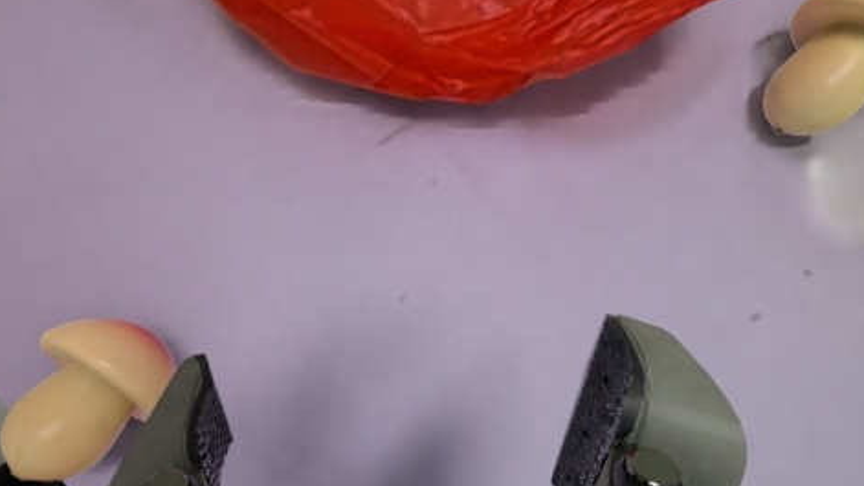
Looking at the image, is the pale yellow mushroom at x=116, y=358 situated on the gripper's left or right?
Left
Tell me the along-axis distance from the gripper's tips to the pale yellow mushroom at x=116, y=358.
About 4.6cm
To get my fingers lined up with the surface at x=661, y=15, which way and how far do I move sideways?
11.7cm right
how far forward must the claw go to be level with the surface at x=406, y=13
About 21.6cm
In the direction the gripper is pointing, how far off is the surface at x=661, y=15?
About 14.5cm
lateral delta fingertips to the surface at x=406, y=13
0.7cm right
